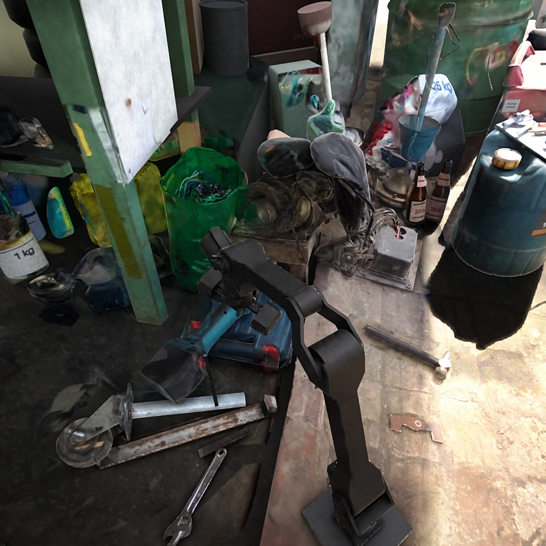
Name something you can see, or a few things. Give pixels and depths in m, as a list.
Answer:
- silver wrench (185,524): 0.807 m
- brown bottle (418,196): 1.368 m
- rusty metal beam (234,417): 0.980 m
- teal cordless angle grinder (182,367): 0.923 m

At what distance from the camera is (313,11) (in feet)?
4.371

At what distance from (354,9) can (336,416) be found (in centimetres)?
177.1

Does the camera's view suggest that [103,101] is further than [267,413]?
No

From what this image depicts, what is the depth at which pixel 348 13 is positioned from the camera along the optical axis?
1.767m

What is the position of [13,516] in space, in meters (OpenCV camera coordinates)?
(-0.518, 0.487, 0.825)

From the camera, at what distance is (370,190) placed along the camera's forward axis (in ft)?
5.153

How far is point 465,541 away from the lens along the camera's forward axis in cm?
76.7

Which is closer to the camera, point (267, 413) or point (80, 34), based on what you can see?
point (80, 34)

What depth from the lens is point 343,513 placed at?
65.5 centimetres

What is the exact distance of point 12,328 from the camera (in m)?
1.174

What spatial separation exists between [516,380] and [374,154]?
941 millimetres

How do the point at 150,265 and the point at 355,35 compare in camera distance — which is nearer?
the point at 150,265

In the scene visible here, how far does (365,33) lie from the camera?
1.845 m

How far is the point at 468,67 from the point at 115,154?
4.630 ft

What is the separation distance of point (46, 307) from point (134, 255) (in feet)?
1.388

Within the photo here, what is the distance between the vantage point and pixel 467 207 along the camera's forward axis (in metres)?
1.221

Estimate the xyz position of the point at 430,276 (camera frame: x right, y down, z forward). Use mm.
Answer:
(484, 12, 1273)
